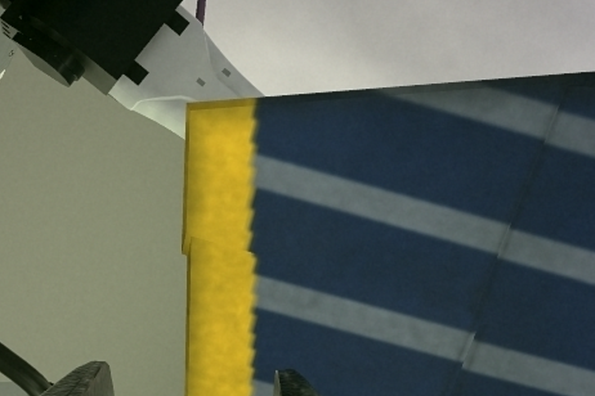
fingertip advance needed to reach the spot at pixel (247, 273)	35 millimeters
fingertips to the spot at pixel (484, 202)	69 millimeters
the spot at pixel (171, 115) side relative to gripper (left/right)	left
measured depth of the spot at pixel (171, 115)	494 millimeters
